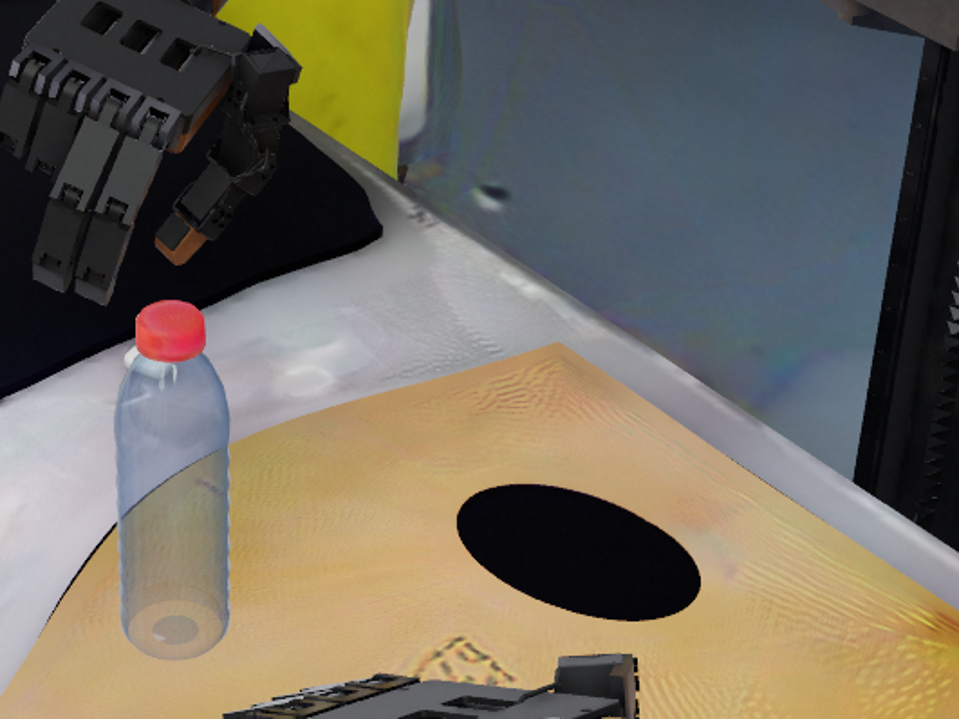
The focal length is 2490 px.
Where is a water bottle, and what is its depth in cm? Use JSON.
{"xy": [185, 541], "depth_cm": 143.5}
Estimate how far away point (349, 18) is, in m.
2.83
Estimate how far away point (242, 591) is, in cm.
154.3
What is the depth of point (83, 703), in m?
1.45
